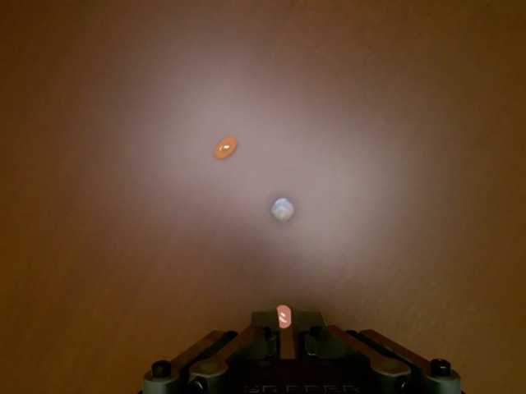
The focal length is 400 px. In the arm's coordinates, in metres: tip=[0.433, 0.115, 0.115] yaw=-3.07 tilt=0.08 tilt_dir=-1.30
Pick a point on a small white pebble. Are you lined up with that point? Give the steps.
Small white pebble: at (283, 205)
Where the gripper would land: (280, 291)
Error right in the picture ≈ 0.002 m
Error up in the picture ≈ 0.060 m
Picture right, in the arm's axes = (cos(yaw), sin(yaw)) = (cos(-3.07), sin(-3.07)) = (-0.997, -0.072)
Picture up, in the arm's axes = (-sin(yaw), cos(yaw)) = (0.072, -0.997)
Move = error right × picture right + error up × picture up = 0.002 × (-0.997, -0.072) + 0.060 × (0.072, -0.997) = (0.002, -0.060) m
Goal = tip + move = (0.433, 0.115) + (0.002, -0.060) = (0.435, 0.055) m
Distance to move = √(0.002² + (-0.060)²) = 0.060 m
Lined up (within 0.02 m)? 0.060 ≥ 0.02, so no
